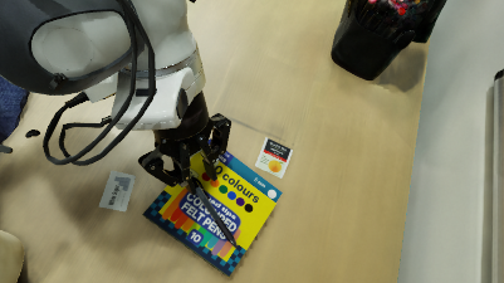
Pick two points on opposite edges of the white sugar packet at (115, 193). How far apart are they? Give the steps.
Actual span: about 5.6 cm
Opposite edges: (112, 208), (122, 172)
Apparent span = sqrt((122 - 112)^2 + (208 - 172)^2) = 37 px
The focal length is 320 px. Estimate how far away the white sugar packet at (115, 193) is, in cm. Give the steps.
Depth = focal length * actual span / apparent span = 320 * 5.6 / 37 = 48.4 cm
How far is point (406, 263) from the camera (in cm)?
64.1
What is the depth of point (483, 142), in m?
0.588
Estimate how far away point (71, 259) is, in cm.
43.4
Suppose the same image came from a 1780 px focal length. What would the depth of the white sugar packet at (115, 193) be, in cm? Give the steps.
Depth = focal length * actual span / apparent span = 1780 * 5.6 / 37 = 269.4 cm
